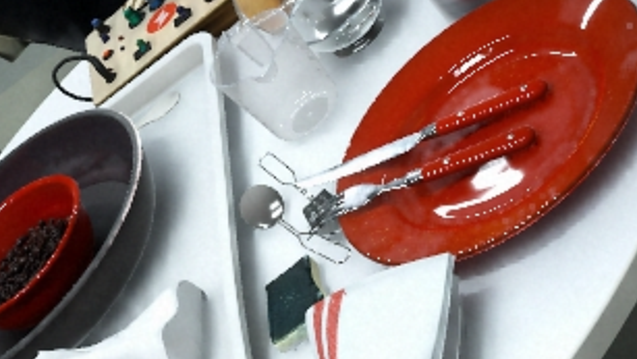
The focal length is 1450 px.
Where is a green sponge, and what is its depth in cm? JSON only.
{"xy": [283, 318], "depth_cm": 106.0}
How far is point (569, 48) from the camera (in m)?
1.046
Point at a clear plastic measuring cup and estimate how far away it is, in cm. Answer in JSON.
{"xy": [274, 57], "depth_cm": 114.7}
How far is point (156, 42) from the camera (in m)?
1.438
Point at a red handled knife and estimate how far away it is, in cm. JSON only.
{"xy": [467, 115], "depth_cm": 105.4}
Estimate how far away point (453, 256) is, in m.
0.942
